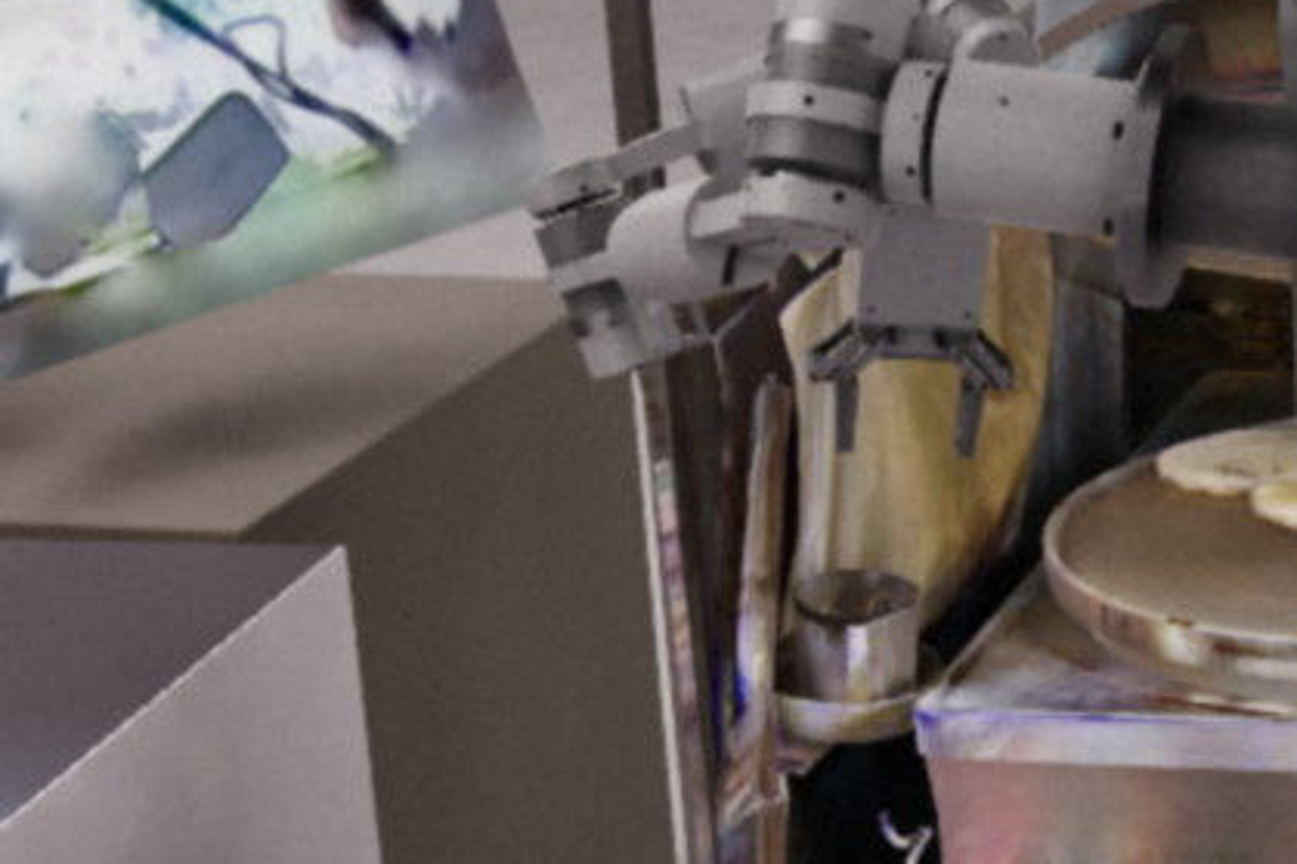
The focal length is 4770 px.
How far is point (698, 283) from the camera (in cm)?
297.7
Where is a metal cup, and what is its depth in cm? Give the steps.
Location: (840, 648)
Opposite edges: (796, 636), (915, 636)
Span in pixels = 915 − 796 = 119 px
Physical span ≈ 8.8 cm
Distance = focal length × physical span ÷ span in pixels = 4770 × 8.8 ÷ 119 = 352.7 cm
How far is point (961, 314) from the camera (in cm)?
338.9
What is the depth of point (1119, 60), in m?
3.49
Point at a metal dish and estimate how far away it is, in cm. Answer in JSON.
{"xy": [821, 716], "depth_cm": 352.6}
